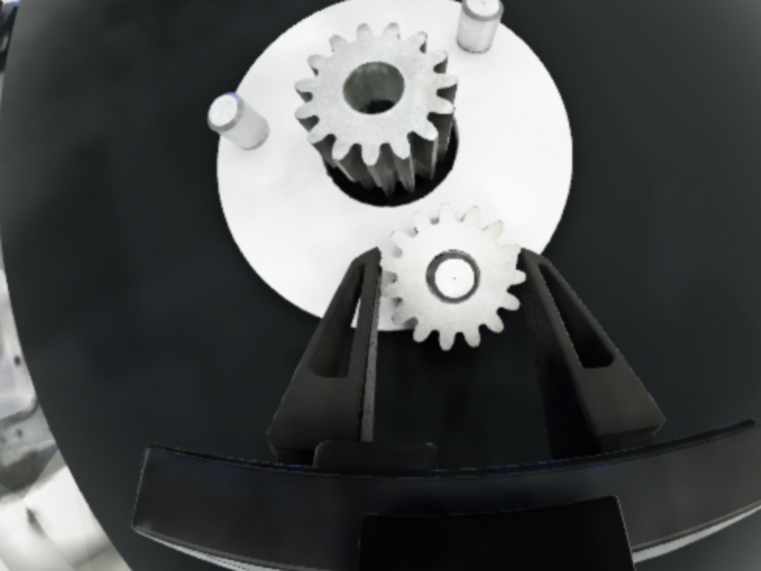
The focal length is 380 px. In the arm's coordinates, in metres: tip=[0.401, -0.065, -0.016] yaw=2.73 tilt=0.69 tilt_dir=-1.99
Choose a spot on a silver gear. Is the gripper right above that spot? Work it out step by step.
Silver gear: pixel (357, 69)
Going straight down, the gripper lands at: (447, 256)
Gap right in the picture ~ -0.025 m
Gap up in the picture ~ 0.048 m
Picture right, in the arm's axes = (cos(yaw), sin(yaw)) = (cos(2.73), sin(2.73)) = (-0.916, 0.400)
Picture up, in the arm's axes = (-sin(yaw), cos(yaw)) = (-0.400, -0.916)
Move = gap right * picture right + gap up * picture up = -0.025 * (-0.916, 0.400) + 0.048 * (-0.400, -0.916) = (0.004, -0.054) m
Goal = tip + move = (0.401, -0.065) + (0.004, -0.054) = (0.405, -0.119) m
Length of the move = sqrt(0.004**2 + (-0.054)**2) = 0.054 m
Lined up (within 0.02 m)? 0.054 >= 0.02, so no
